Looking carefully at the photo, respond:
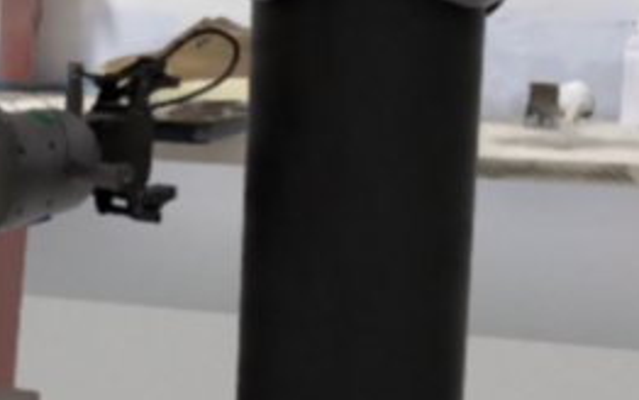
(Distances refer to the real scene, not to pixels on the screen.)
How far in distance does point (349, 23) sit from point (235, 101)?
2.111ft

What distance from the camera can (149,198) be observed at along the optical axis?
0.587 metres

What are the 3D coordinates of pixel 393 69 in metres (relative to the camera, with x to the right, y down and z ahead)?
(0.036, -0.065, 0.444)

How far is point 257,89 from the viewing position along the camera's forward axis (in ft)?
1.573

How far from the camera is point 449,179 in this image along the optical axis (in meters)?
0.469

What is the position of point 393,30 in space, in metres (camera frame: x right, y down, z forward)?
(0.036, -0.084, 0.440)

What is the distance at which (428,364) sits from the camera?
48.0 cm

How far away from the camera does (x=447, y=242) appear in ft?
1.561

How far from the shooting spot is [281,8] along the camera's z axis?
0.456m

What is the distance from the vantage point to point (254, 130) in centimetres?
48.5

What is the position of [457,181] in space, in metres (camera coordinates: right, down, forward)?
(0.070, -0.010, 0.474)

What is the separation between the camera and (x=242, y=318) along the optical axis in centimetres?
51.1

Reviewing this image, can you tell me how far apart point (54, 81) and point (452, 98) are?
86.7cm

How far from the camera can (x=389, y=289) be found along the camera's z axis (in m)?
0.463
